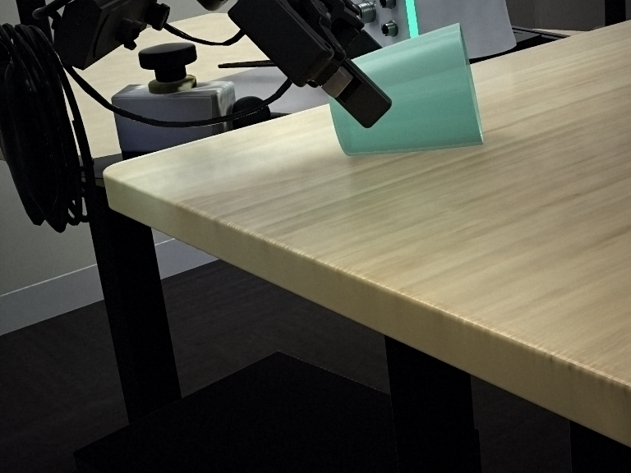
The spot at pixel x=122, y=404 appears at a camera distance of eight feet.
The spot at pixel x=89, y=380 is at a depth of eight feet.
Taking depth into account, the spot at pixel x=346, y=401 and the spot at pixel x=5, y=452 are three feet apart.
